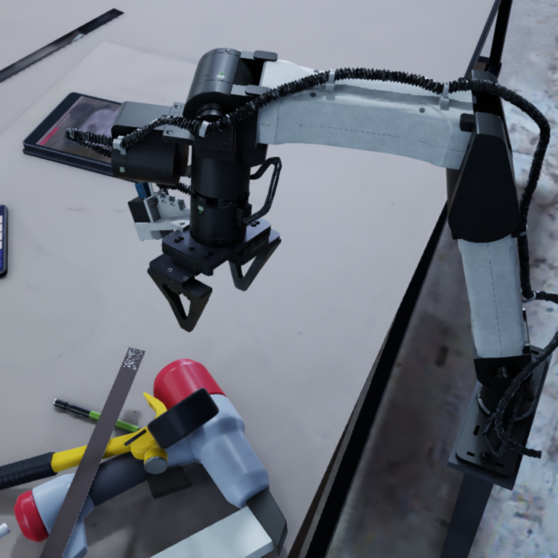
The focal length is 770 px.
Of the long black straightedge at (14, 66) and the long brownish-grey ruler at (86, 463), the one farther from the camera is the long black straightedge.
Of point (415, 10) and point (285, 451), the one farther from the camera is point (415, 10).
Of point (468, 88) and point (57, 491), the one farther from the camera is point (57, 491).
The camera sees point (407, 261) at a depth of 1.163 m.
Between the long brownish-grey ruler at (86, 463) and the long black straightedge at (14, 66), the distance is 0.983 m.
Going straight from point (221, 317) to point (468, 88) covers 0.564 m.
The range from the camera to point (221, 317) is 1.108 m.
The vector from point (285, 451) to point (376, 195) has a length of 0.485 m.
